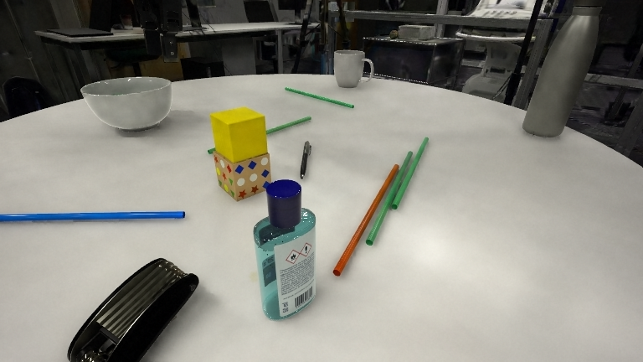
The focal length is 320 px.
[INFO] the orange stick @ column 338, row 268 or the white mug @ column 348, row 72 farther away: white mug
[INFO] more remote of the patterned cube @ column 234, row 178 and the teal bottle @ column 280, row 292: patterned cube
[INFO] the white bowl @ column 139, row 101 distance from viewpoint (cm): 56.2
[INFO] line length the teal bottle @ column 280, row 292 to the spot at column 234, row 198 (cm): 19.8
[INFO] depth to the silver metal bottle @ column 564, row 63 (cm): 55.2
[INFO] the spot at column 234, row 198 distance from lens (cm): 40.9
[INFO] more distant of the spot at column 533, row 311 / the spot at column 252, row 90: spot at column 252, row 90
